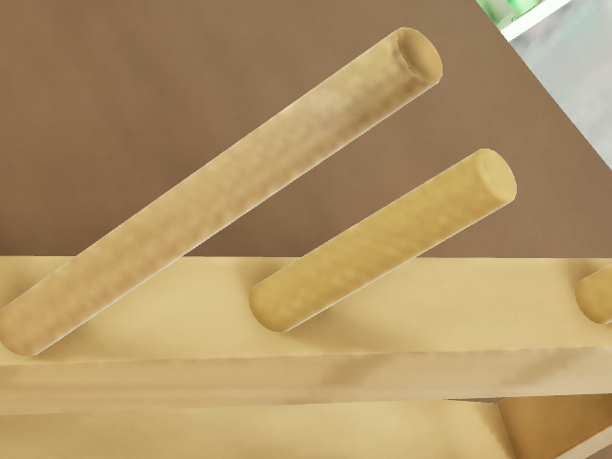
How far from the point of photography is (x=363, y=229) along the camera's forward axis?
30.9 cm

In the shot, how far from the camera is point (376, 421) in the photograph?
414mm

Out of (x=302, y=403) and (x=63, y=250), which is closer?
(x=302, y=403)

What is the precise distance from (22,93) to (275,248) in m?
0.071

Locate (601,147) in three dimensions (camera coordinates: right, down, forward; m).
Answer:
(0.101, -0.028, 0.697)

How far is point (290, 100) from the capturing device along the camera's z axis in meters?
0.477

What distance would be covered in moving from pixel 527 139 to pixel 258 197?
0.294 m

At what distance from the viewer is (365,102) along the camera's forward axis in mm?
258

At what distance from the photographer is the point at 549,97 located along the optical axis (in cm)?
57.8

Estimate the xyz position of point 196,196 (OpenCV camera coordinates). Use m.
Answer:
(-0.015, -0.004, 0.272)

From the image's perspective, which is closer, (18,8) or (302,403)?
(302,403)

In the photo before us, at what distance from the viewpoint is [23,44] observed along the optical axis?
41.2 centimetres

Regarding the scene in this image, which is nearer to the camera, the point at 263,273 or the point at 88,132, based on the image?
the point at 263,273

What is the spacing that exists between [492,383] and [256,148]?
0.112 metres

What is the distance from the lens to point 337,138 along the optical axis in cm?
26.2

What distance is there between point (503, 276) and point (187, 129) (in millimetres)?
108

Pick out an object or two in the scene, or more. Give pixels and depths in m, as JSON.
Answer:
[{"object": "wooden plate rack", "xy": [571, 348], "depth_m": 0.358}]

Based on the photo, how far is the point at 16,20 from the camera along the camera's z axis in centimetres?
41.4
